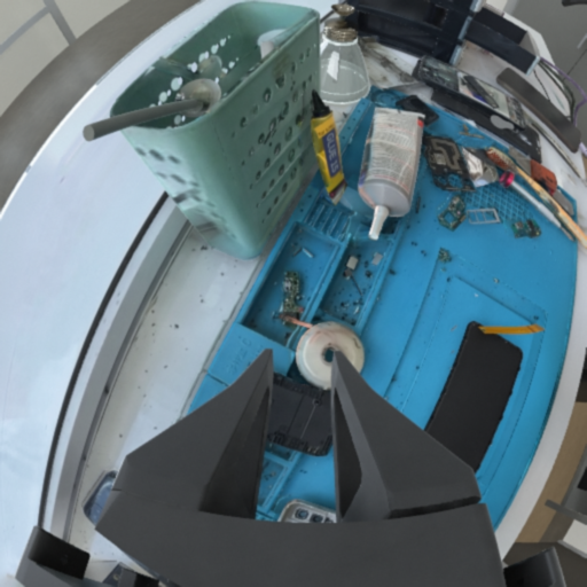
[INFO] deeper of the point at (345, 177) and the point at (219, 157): The point at (345, 177).
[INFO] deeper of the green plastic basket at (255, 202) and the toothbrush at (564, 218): The toothbrush.
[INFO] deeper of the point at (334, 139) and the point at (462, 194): The point at (462, 194).
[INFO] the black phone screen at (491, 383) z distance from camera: 200 millimetres.
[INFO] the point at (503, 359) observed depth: 204 millimetres.
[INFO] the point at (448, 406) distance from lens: 198 millimetres.
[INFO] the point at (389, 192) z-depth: 194 millimetres.
